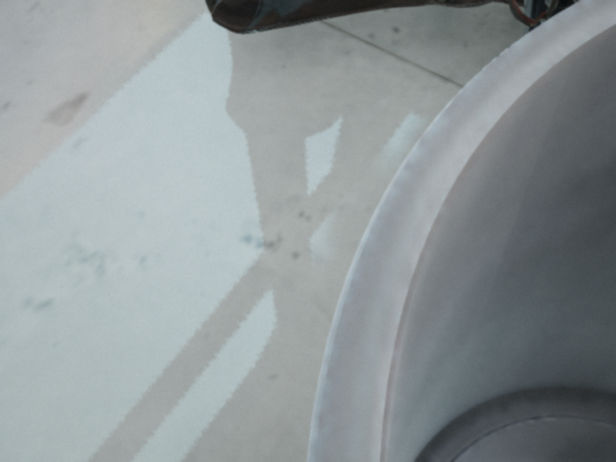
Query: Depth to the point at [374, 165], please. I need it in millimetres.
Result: I'd estimate 403mm.
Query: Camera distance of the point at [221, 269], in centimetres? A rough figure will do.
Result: 37cm, roughly.
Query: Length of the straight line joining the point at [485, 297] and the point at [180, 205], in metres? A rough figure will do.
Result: Approximately 0.24m.
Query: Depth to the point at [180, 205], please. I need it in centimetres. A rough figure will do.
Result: Roughly 39cm.
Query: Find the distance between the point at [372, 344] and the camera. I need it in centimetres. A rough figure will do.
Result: I'd estimate 9cm.
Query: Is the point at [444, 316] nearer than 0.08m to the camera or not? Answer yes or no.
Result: No.
